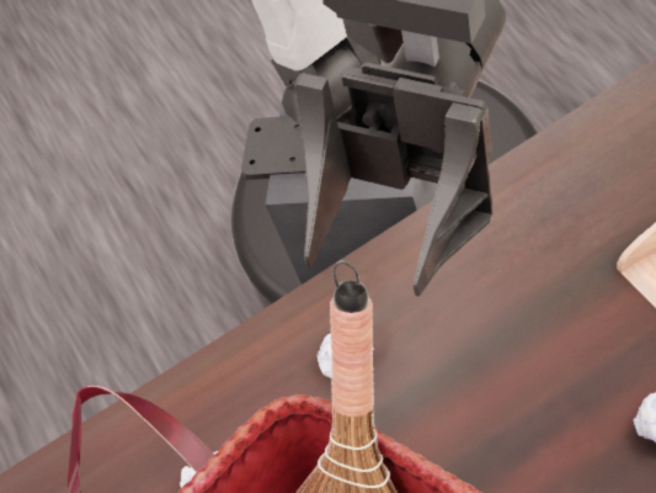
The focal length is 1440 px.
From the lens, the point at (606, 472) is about 111 cm away.
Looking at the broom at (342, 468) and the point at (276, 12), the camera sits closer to the broom at (342, 468).
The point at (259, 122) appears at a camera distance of 141 cm.
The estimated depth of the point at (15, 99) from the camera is 256 cm.
